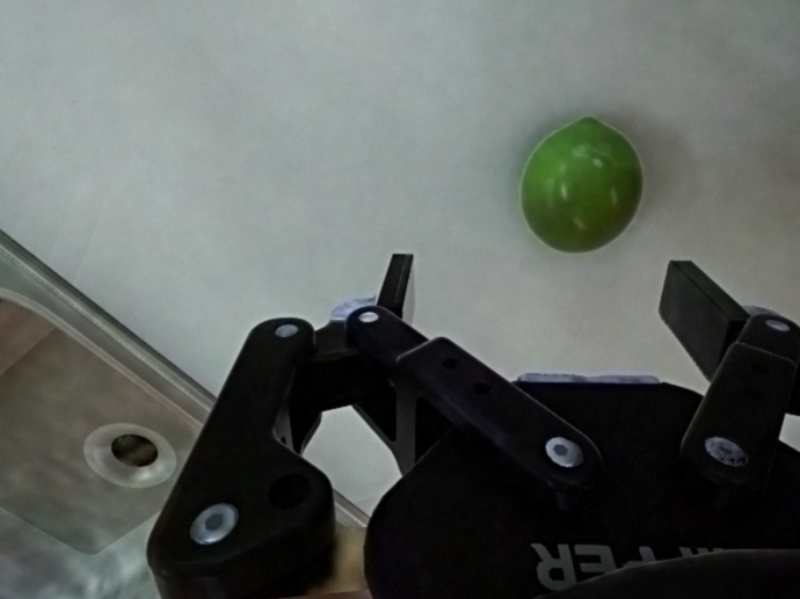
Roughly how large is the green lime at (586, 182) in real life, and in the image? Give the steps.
Actual size ~ 6.0 cm
Edges: (534, 235), (629, 140)
Apparent size = sqrt((629 - 534)**2 + (235 - 140)**2) = 134 px
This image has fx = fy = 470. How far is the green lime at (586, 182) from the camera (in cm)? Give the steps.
Distance from the camera = focal length * actual size / apparent size = 470 * 6.0 / 134 = 21.0 cm
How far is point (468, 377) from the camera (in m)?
0.087
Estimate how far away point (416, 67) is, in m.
0.232
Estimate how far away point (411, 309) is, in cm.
14.9
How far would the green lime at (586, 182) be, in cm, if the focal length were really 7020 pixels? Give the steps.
Distance from the camera = focal length * actual size / apparent size = 7020 * 6.0 / 134 = 314.3 cm
